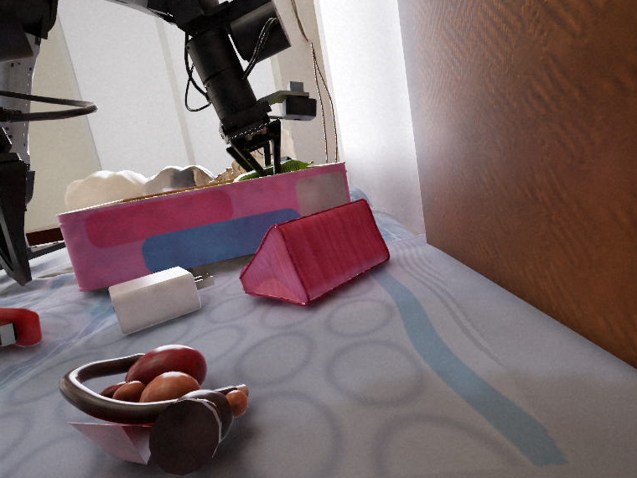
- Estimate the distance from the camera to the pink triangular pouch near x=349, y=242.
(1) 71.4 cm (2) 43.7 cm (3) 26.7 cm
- 3
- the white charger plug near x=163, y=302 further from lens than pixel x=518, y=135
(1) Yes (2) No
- 1
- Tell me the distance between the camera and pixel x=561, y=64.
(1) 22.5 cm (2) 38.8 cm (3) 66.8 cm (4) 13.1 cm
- 4
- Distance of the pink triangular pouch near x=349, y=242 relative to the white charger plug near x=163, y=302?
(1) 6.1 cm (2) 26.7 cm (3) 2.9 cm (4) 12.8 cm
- 4
